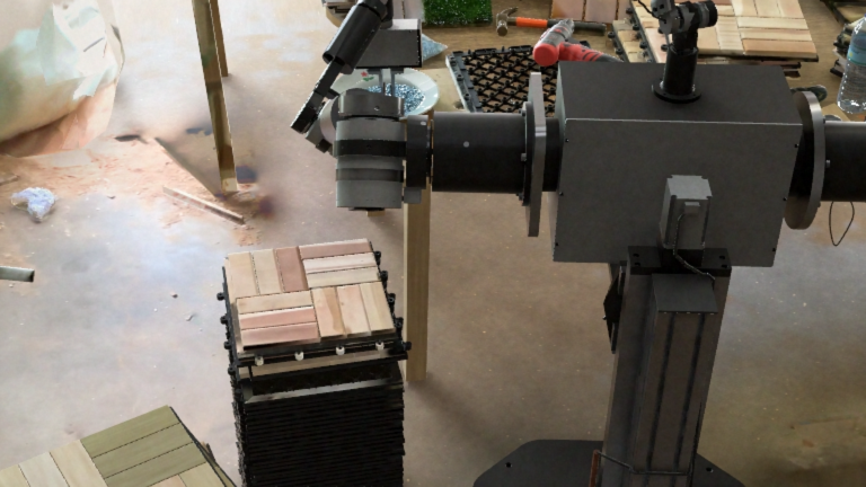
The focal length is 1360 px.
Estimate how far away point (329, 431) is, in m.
2.583
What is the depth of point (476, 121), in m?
1.979
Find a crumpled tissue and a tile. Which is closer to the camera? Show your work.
Crumpled tissue: at (33, 201), depth: about 375.6 cm
Tile: at (365, 315), depth: about 254.3 cm
Compare the depths: 254.3 < 375.6
Closer to the camera: tile
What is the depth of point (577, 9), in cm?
299.7
